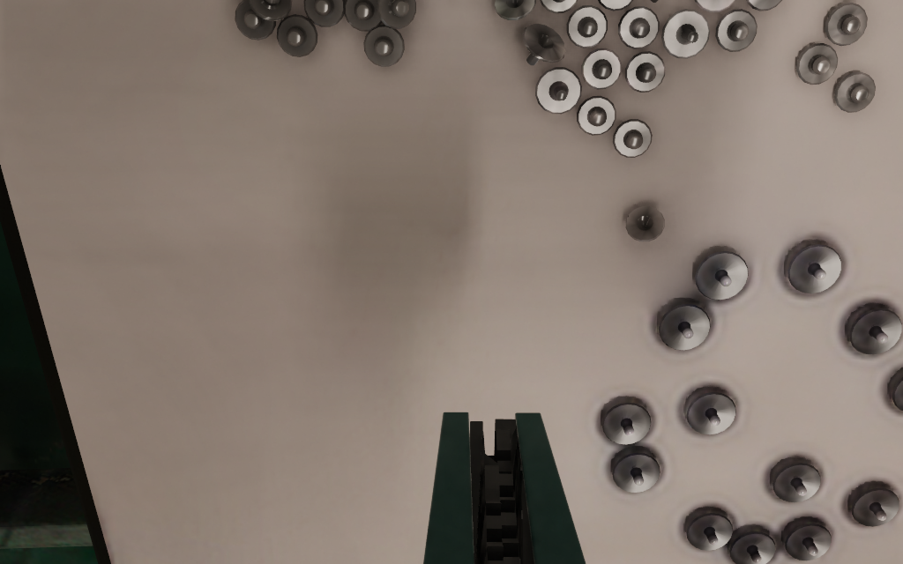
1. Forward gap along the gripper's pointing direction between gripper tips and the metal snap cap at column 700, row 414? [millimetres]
63 mm.
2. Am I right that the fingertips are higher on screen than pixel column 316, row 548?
Yes.
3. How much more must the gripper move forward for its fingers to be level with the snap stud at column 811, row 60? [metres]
0.064 m.
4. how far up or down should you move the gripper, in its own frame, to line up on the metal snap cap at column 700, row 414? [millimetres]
Down by 27 mm.
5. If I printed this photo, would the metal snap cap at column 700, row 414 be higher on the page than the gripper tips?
Yes.
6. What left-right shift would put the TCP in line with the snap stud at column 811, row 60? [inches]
Right by 2.7 in.
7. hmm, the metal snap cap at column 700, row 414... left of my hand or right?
Right.
